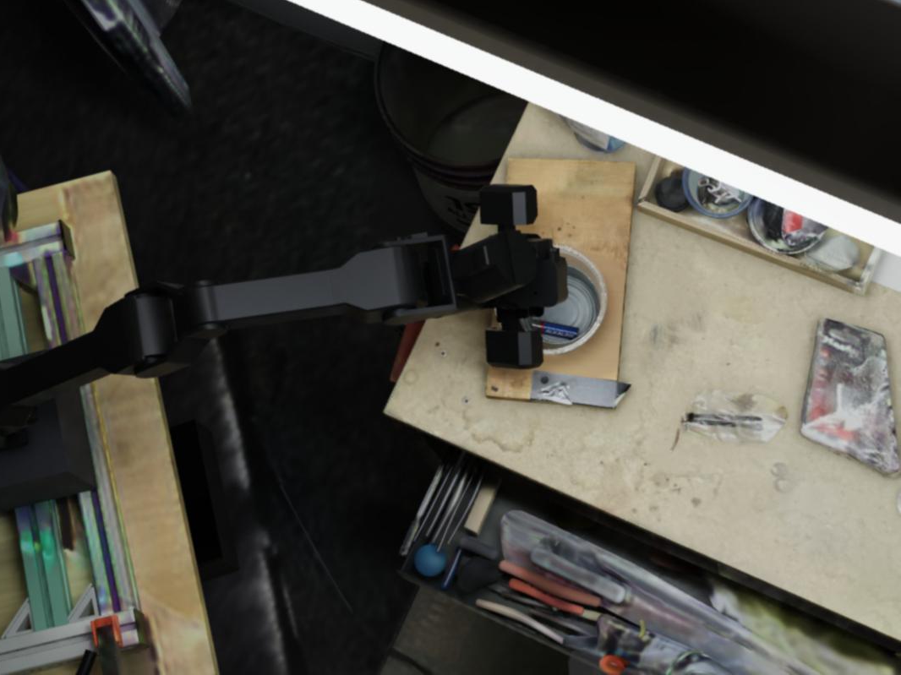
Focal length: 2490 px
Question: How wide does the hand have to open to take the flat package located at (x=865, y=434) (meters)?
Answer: 0.09 meters, roughly.

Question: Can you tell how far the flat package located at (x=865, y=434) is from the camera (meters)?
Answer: I'd estimate 2.55 meters.

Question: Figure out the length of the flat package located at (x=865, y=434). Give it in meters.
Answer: Roughly 0.13 meters at its longest.

